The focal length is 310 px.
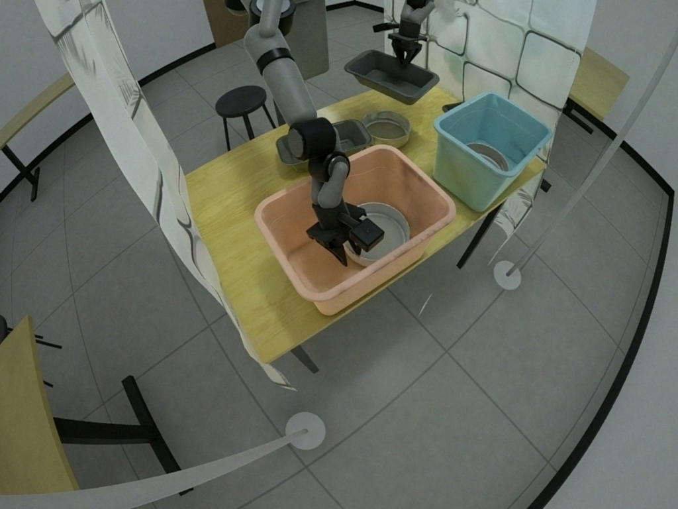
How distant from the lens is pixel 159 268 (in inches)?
60.57

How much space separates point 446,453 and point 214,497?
103.7 centimetres

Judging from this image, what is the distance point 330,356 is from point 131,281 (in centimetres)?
123.3

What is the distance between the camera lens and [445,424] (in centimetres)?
112.1

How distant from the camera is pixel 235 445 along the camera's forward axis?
1102mm

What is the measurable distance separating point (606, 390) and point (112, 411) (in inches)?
103.64

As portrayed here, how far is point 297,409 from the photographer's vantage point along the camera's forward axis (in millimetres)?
1184

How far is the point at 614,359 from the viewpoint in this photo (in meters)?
1.151

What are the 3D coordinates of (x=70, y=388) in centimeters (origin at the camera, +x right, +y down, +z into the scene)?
(-157.6, 78.3, 117.8)

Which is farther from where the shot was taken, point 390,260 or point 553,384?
point 553,384

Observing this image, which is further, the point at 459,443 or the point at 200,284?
the point at 200,284

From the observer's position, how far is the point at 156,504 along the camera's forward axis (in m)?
0.923

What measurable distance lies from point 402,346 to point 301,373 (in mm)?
461

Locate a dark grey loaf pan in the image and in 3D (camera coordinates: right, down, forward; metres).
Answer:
[409, 85], at (0.195, -0.467, 0.743)

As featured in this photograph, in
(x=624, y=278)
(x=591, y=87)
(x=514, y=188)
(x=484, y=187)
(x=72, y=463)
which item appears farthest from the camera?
(x=624, y=278)

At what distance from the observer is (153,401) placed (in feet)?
3.888

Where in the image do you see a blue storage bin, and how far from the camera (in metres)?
(455, 161), 0.664 metres

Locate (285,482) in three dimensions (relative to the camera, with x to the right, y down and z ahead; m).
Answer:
(-0.224, 0.960, 1.024)

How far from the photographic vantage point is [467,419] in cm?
112.3
